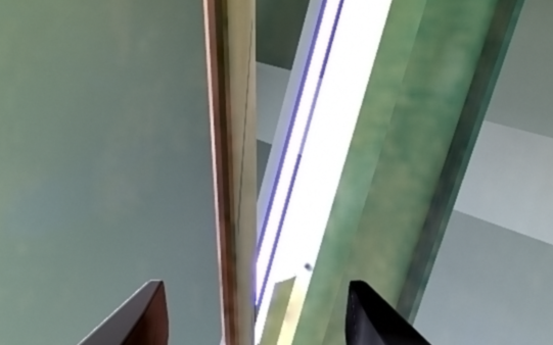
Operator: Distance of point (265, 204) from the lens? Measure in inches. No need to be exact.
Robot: 46 inches
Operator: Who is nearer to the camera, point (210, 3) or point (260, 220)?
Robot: point (210, 3)
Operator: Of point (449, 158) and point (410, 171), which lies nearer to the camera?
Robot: point (410, 171)
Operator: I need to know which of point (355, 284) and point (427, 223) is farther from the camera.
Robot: point (427, 223)
